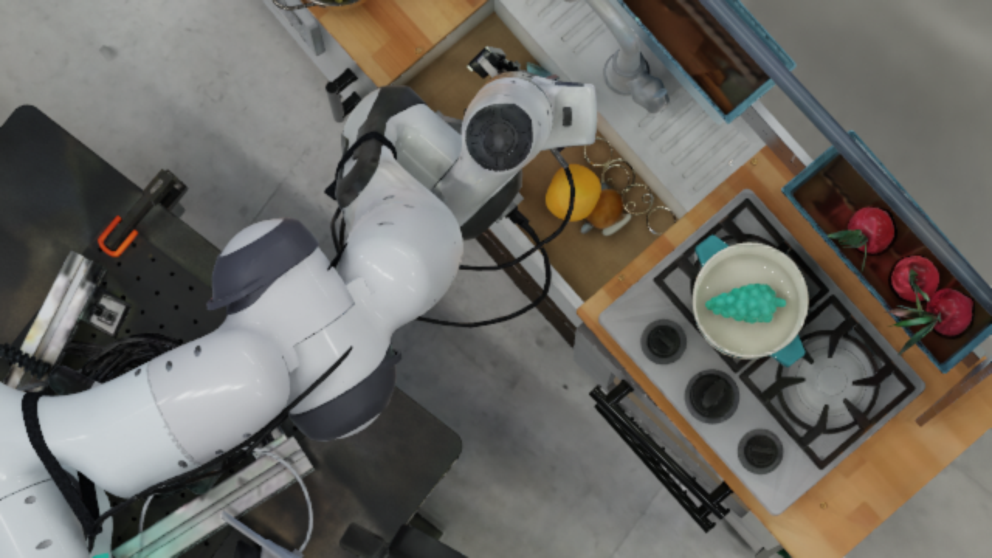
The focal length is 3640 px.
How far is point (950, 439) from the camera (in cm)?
396.2
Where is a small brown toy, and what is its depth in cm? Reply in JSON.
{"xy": [609, 216], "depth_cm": 404.9}
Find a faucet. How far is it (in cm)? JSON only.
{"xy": [633, 87], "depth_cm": 395.5}
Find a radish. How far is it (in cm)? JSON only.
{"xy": [943, 316], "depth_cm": 380.8}
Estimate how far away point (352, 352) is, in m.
3.417
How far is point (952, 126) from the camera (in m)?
4.586
